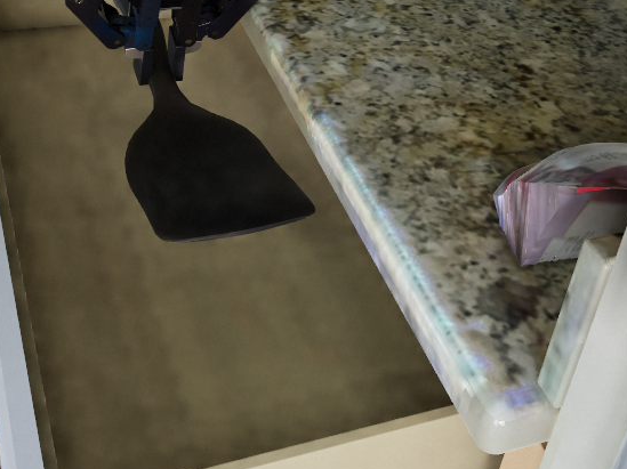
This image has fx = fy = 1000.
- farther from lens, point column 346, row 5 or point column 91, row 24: point column 346, row 5
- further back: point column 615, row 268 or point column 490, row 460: point column 490, row 460
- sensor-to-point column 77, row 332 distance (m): 0.749
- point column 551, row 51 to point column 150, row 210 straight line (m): 0.375
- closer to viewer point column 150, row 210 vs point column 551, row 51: point column 150, row 210
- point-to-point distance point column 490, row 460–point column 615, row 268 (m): 0.247
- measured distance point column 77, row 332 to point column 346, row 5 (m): 0.332
